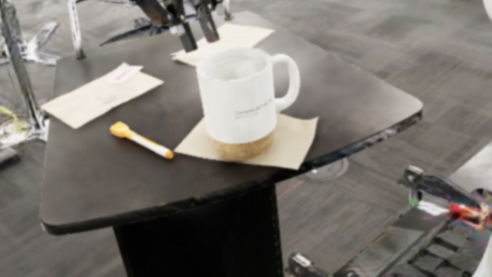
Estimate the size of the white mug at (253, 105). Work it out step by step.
Actual size ≈ 13.3 cm
Endpoints: (243, 47), (262, 155)
Apparent size = √((262 − 243)² + (155 − 47)²) = 110 px
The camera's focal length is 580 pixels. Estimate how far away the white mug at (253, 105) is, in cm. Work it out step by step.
Distance from the camera = focal length × actual size / apparent size = 580 × 13.3 / 110 = 70.1 cm
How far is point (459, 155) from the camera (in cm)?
229.7
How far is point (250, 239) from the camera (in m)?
1.297
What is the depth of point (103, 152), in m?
0.771
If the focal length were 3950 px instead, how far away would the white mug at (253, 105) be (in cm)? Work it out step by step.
Distance from the camera = focal length × actual size / apparent size = 3950 × 13.3 / 110 = 477.6 cm
